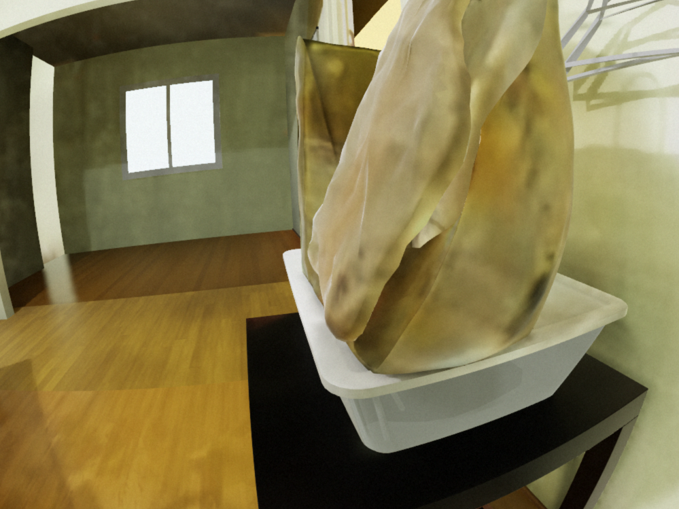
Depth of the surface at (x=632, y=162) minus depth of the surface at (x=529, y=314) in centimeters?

about 12.7 cm

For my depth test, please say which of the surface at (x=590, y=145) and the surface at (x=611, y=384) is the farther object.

the surface at (x=590, y=145)

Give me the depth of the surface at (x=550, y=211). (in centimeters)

about 25.1 cm

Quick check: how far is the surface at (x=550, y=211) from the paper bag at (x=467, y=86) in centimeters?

about 12.6 cm

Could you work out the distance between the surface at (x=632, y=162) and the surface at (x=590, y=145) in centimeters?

about 9.2 cm

